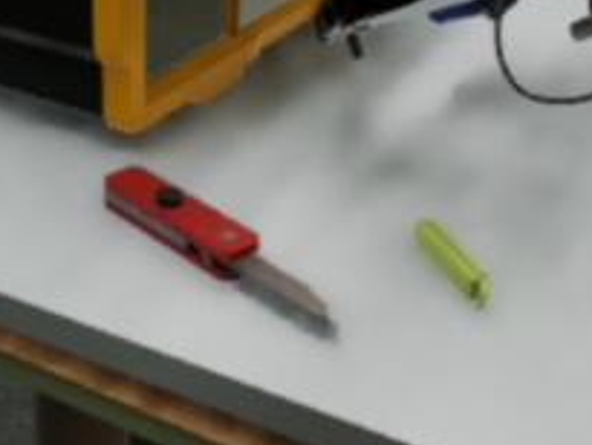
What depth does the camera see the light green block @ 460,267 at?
About 19.1 inches.
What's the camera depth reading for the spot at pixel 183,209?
About 19.7 inches.
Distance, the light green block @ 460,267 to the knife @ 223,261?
About 4.2 inches.
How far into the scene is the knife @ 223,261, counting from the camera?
About 18.7 inches.
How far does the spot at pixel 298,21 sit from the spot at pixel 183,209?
About 11.4 inches.
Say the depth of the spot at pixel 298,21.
About 29.5 inches.
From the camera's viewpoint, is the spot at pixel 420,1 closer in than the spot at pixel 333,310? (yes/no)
No.
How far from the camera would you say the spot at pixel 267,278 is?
About 18.4 inches.
